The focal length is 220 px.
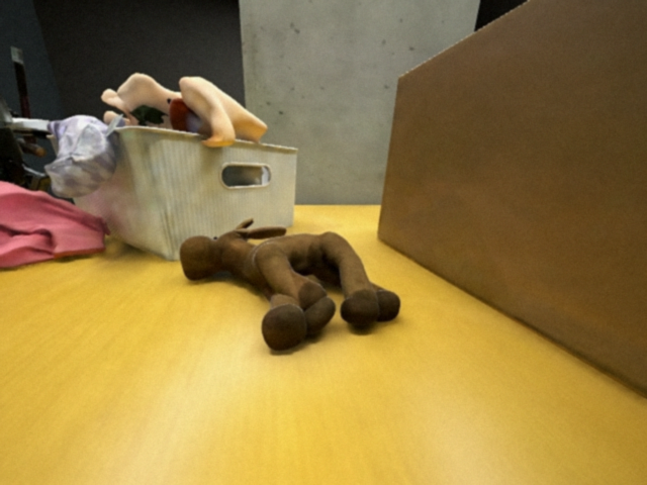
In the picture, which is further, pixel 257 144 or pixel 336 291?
pixel 257 144

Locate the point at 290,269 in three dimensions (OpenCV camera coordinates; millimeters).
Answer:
(-29, 23, 196)

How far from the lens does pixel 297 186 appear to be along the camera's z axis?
2.587ft

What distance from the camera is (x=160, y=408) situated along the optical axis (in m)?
0.12

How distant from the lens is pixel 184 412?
0.397 feet

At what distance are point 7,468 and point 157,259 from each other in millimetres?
246

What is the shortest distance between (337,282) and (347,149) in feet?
2.19

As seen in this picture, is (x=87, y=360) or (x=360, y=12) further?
(x=360, y=12)

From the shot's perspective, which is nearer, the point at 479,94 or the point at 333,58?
the point at 479,94

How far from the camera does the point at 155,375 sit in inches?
5.57

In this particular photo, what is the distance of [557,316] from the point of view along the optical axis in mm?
175

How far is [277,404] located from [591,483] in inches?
5.82

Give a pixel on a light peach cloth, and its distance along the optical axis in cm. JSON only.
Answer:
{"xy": [208, 104], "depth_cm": 27.4}

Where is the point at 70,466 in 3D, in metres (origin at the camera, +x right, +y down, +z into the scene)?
(-0.111, 0.098, 0.098)

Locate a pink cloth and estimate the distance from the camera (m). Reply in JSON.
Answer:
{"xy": [57, 229], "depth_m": 0.300}

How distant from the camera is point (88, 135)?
25.5 centimetres

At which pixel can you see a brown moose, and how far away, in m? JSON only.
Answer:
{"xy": [291, 254], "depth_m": 0.218}

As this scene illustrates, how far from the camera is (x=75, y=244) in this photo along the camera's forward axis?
30.2 cm

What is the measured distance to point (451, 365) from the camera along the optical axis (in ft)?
0.52

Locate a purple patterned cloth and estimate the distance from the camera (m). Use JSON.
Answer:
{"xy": [80, 146], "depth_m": 0.252}

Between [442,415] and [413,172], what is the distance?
28.5 cm
